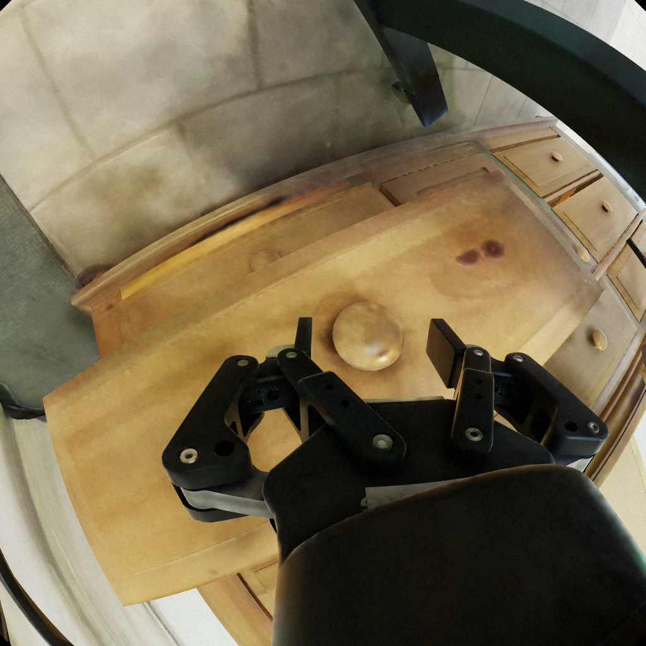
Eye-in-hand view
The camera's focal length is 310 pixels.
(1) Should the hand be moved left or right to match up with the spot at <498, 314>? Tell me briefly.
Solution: right
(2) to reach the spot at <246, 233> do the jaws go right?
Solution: no
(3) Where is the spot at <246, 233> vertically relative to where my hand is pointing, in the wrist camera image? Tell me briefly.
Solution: That's 0.3 inches up, gripper frame.
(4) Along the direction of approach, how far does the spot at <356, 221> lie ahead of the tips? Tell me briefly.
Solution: 15.2 inches.
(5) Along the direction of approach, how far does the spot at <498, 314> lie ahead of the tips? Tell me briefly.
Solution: 1.8 inches or so.
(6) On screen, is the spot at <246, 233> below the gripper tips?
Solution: No.
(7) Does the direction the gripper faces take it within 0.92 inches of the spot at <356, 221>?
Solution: no
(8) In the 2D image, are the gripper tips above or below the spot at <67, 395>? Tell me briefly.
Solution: The gripper tips appear above the spot at <67, 395> in the 2D image.
